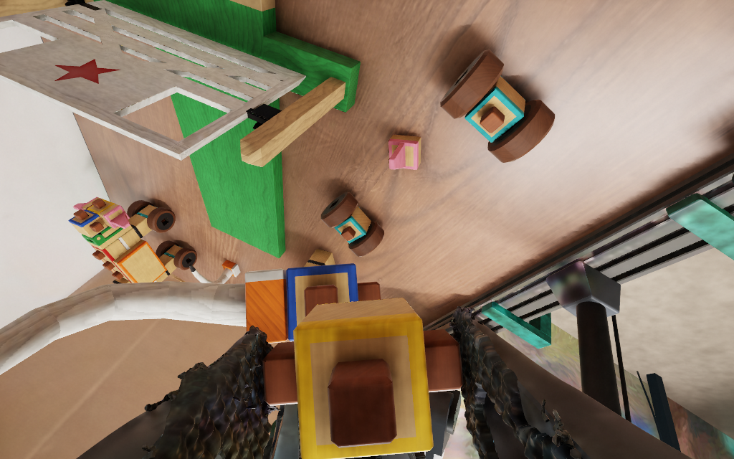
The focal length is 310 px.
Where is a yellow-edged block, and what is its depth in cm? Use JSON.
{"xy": [352, 407], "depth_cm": 6.1}
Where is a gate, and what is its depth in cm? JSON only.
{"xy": [117, 79], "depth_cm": 23.4}
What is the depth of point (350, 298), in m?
0.136
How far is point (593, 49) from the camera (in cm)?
22.2
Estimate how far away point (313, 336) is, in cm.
7.3
